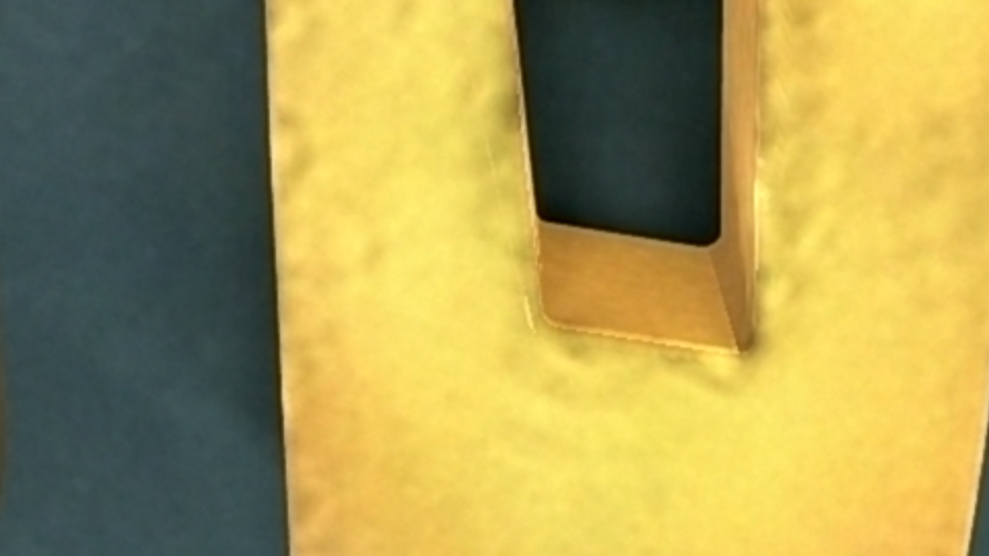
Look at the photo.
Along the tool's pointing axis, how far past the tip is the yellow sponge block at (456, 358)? Roughly 0.03 metres.
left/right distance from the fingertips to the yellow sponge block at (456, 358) My estimate is 0.01 metres to the left.
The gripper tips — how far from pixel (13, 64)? Roughly 0.08 metres.
